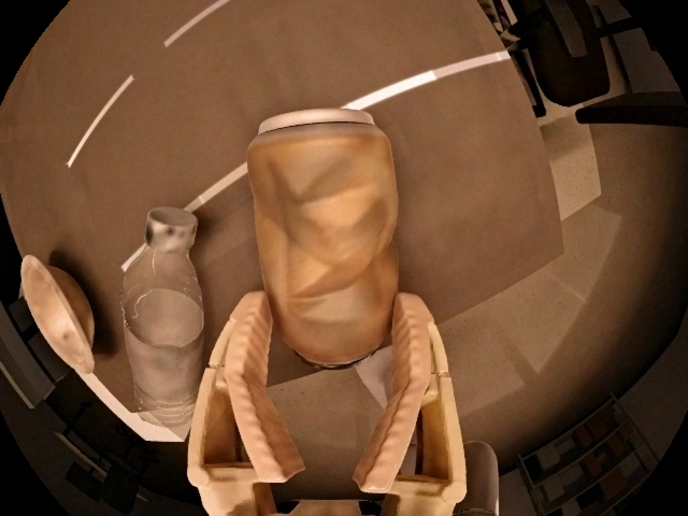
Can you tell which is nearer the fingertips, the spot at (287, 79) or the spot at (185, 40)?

spot at (287, 79)

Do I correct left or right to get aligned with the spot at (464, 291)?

right

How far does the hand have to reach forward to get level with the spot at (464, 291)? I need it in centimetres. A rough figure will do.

3

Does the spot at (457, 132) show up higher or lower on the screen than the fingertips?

higher

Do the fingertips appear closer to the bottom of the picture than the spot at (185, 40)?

yes

